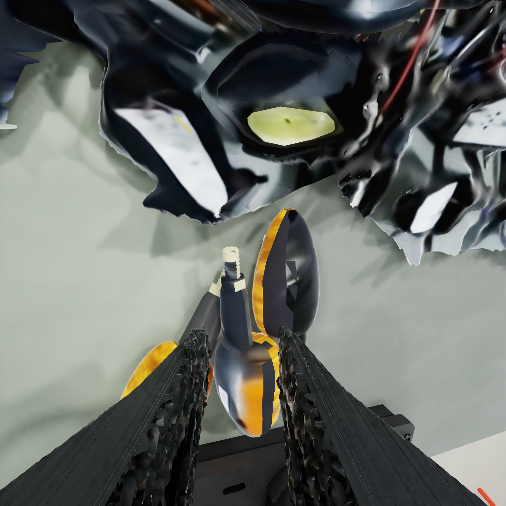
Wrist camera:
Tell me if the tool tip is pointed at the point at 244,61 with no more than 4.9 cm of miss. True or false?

False.

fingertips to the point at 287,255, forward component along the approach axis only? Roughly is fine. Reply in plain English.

The along-axis distance from the fingertips to the point at 287,255 works out to 6 cm.

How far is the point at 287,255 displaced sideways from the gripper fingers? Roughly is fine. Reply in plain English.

Relative to the jaws, the side-to-side position of the point at 287,255 is 2 cm to the right.

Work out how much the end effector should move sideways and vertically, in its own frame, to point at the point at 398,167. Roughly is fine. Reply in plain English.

Aligning the claw with the point at 398,167 in gripper coordinates takes 10 cm to the right and 3 cm up.

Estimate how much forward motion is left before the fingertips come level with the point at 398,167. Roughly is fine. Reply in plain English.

In the gripper's forward direction, the gap from the tips to the point at 398,167 measures 12 cm.

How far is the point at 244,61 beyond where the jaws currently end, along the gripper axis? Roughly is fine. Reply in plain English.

Moving straight along its axis, the tool tip reaches the level of the point at 244,61 after 8 cm.

